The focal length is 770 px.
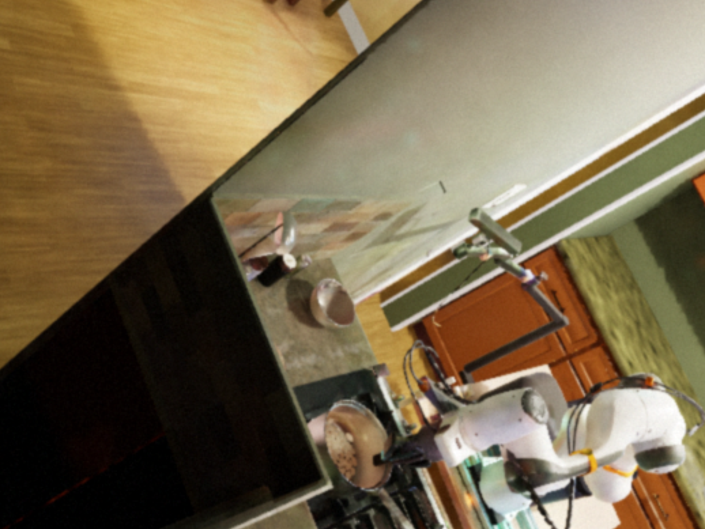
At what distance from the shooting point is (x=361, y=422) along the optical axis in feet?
5.09

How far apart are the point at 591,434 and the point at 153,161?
210.1 cm

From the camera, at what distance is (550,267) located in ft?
10.64

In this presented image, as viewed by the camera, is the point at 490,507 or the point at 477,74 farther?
the point at 490,507

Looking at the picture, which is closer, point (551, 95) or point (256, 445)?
point (256, 445)

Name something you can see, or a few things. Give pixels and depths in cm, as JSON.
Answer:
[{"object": "steel bowl", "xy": [342, 310], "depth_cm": 186.3}, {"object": "steel pot", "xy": [366, 448], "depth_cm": 156.0}]

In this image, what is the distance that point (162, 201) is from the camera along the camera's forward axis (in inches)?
116.66

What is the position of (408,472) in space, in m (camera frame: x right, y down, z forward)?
(0.129, 0.477, 1.754)

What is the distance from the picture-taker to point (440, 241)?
2.37 metres

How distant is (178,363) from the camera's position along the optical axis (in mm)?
1376

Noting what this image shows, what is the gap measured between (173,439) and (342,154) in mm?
601

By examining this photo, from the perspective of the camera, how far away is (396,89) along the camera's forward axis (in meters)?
1.23

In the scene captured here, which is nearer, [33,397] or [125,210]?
[33,397]

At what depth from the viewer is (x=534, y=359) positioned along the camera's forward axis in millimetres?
3305

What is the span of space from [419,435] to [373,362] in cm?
46.5

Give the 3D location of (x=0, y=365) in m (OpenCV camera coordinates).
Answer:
(-1.001, 0.287, 2.195)

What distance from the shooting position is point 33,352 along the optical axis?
172.0 centimetres

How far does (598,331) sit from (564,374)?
0.24 m
